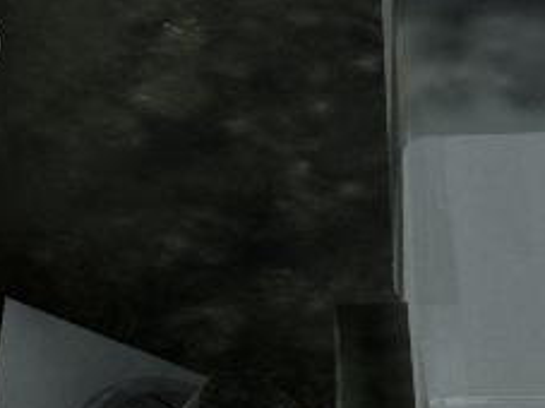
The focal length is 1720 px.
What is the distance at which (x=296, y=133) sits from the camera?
311 millimetres

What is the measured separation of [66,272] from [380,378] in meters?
0.192

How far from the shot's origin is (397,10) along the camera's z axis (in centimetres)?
17.7

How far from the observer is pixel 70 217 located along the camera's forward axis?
0.321 meters

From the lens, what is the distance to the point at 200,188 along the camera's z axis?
1.043 feet

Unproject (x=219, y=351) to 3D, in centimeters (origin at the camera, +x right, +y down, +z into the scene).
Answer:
(-1.1, 3.0, 34.3)

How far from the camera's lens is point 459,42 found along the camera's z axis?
169 mm

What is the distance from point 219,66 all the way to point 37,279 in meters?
0.060

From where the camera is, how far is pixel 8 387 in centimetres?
29.7

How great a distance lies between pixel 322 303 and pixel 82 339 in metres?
0.049

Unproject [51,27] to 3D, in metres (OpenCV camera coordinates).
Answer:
(-0.038, -0.030, 0.296)

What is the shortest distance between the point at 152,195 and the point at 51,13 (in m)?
0.043

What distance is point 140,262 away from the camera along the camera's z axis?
0.328 meters

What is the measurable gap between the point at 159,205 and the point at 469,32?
6.14 inches

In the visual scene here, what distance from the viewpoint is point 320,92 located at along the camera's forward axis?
0.306 m

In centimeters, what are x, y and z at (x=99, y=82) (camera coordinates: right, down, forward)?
(-3.1, -2.1, 30.3)

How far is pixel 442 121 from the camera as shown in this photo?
6.26 inches
